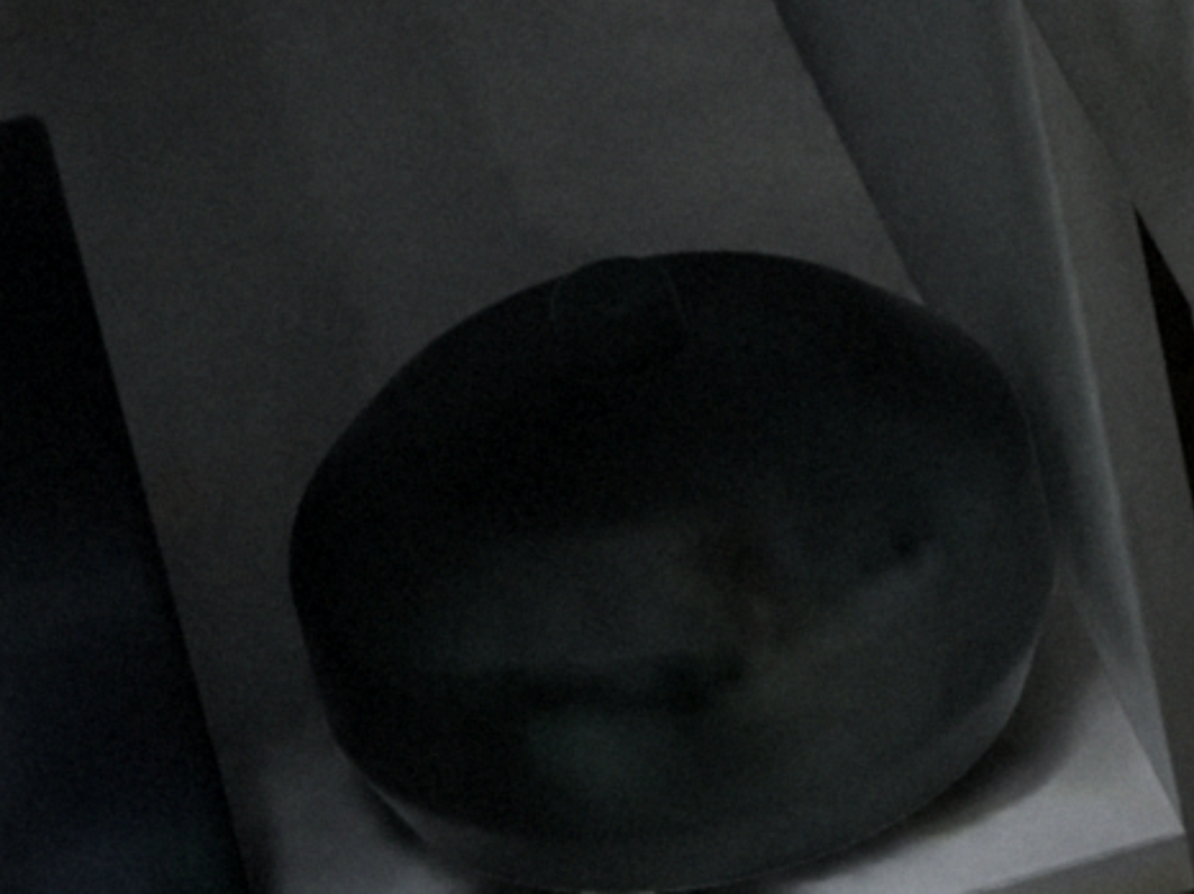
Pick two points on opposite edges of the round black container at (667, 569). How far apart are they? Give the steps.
Physical size ≈ 20.1 cm
Edge pixels: (307, 660), (1039, 477)
Apparent size = √((1039 − 307)² + (660 − 477)²) = 755 px
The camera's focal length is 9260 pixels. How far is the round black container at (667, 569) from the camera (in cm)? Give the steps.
Depth = focal length × physical size ÷ apparent size = 9260 × 20.1 ÷ 755 = 246.5 cm
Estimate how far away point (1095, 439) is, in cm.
239.7
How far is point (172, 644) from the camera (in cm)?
243.4
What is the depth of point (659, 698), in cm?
240.6
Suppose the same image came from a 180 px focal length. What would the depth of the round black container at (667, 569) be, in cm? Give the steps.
Depth = focal length × physical size ÷ apparent size = 180 × 20.1 ÷ 755 = 4.8 cm
